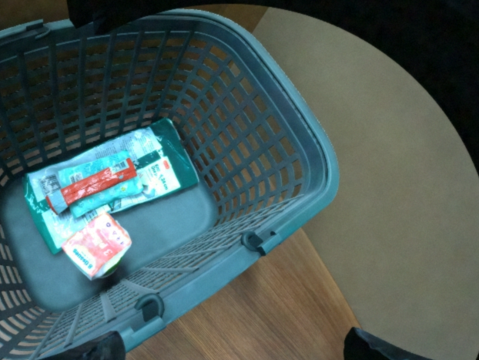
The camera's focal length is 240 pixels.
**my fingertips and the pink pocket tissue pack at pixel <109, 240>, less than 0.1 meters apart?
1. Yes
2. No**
2. No

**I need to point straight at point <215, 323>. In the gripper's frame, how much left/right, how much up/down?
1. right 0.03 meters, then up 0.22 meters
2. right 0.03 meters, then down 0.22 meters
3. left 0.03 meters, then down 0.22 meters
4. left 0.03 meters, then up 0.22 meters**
3. left 0.03 meters, then down 0.22 meters

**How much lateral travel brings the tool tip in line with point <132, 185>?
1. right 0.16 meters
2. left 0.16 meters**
2. left 0.16 meters

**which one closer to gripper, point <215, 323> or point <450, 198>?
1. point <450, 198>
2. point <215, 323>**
2. point <215, 323>

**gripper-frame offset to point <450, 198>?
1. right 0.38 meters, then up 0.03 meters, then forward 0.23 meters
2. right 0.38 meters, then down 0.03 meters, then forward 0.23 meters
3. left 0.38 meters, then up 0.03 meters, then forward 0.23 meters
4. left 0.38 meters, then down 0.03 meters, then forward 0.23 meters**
1. right 0.38 meters, then up 0.03 meters, then forward 0.23 meters

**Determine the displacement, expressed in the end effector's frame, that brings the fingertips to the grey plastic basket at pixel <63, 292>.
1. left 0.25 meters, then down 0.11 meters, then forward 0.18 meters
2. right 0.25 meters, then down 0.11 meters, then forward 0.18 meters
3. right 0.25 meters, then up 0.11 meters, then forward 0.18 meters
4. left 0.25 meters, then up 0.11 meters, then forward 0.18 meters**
1. left 0.25 meters, then down 0.11 meters, then forward 0.18 meters

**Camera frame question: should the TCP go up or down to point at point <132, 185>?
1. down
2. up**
2. up

